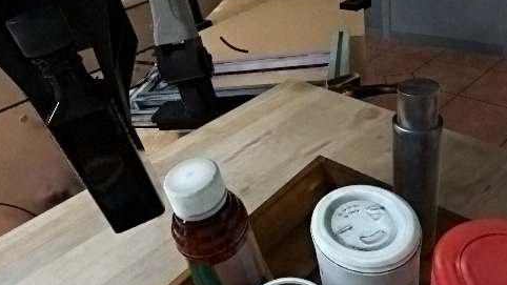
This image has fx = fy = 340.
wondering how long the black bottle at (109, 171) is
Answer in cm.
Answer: 12.7
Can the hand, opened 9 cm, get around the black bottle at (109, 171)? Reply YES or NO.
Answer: YES
